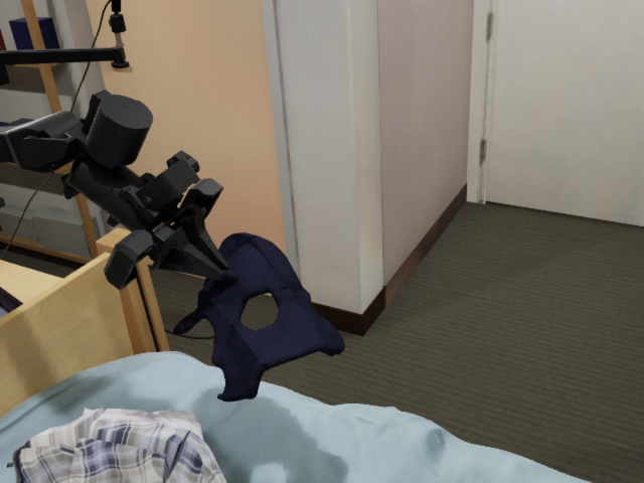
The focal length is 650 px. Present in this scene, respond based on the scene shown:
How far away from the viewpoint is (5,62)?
1.279m

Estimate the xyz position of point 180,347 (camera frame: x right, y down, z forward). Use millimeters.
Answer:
(-559, 420, 2560)

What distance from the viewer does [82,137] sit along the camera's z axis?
715 mm

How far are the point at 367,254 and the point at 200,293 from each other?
1696 mm

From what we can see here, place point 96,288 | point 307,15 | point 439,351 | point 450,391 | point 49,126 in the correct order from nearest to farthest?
point 49,126 < point 96,288 < point 307,15 < point 450,391 < point 439,351

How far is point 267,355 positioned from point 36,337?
576 mm

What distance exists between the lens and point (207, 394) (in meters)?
1.103

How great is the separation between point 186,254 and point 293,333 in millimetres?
150

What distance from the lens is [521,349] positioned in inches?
94.66

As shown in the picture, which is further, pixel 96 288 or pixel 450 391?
pixel 450 391

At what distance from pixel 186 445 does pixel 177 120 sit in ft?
6.650

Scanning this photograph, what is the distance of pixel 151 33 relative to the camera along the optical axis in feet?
8.153

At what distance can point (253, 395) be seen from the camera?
697 millimetres

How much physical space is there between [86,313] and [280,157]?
1.253m

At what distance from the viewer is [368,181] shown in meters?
2.328

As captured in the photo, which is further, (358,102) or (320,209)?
(320,209)

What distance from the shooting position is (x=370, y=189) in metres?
2.358

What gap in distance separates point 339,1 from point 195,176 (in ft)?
4.680

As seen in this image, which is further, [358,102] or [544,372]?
[544,372]

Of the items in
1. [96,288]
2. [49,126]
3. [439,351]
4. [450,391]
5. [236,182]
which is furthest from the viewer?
[236,182]

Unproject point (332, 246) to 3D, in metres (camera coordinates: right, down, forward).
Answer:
(0.039, 0.017, 2.418)

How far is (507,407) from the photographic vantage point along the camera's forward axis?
2152mm

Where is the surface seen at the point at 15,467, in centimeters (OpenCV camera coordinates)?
(-38.2, 28.2, 80.8)
